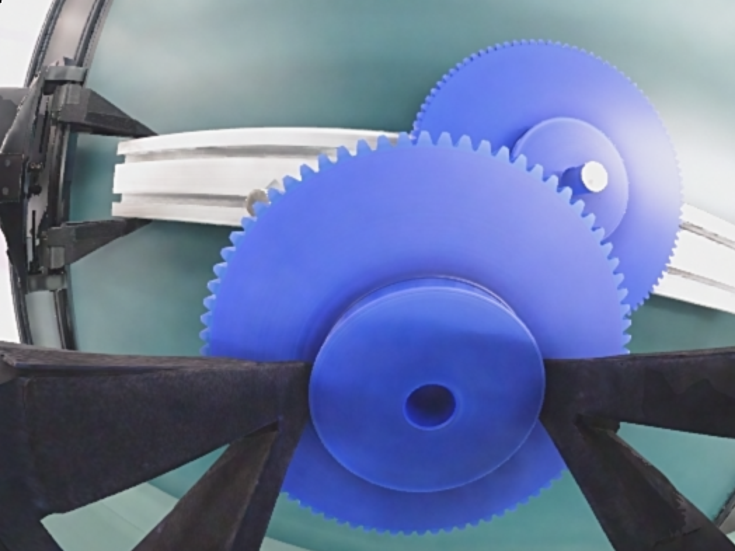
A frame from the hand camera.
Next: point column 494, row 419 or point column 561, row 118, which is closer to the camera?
point column 494, row 419
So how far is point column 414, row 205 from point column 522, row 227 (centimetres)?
approx. 2.6 cm
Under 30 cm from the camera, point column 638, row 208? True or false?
true
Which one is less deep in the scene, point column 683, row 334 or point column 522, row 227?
point column 522, row 227
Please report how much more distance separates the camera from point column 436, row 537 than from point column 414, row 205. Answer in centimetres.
approx. 16.6 cm
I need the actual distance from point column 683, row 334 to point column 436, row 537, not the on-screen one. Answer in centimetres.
approx. 27.7 cm
